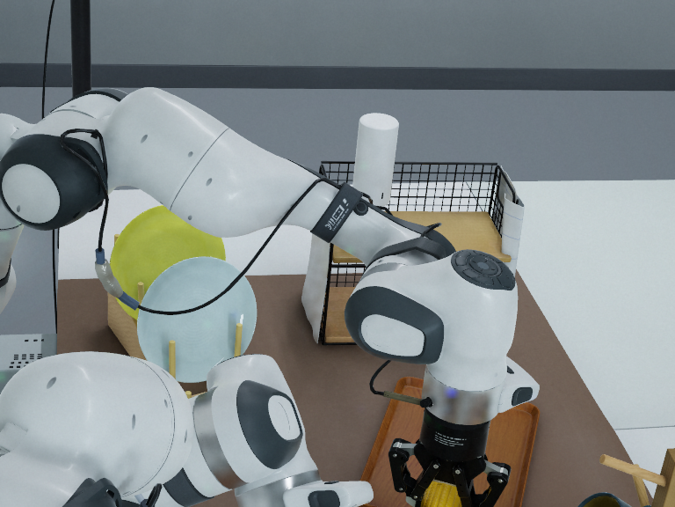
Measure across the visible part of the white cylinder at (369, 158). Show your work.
Actual span ≈ 5.8 cm
Edge pixels: (356, 157), (394, 161)
Span in the image = sqrt((394 - 356)^2 + (161 - 157)^2) = 38 px
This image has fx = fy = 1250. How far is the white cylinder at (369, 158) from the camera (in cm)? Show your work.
Distance from the camera = focal length * actual span / span in the image = 1250 * 5.8 / 38 = 190.8 cm
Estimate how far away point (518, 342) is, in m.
2.030
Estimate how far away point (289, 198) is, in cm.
136.9
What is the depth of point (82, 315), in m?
1.991
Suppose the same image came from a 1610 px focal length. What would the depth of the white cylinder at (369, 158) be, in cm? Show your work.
Distance from the camera = focal length * actual span / span in the image = 1610 * 5.8 / 38 = 245.7 cm
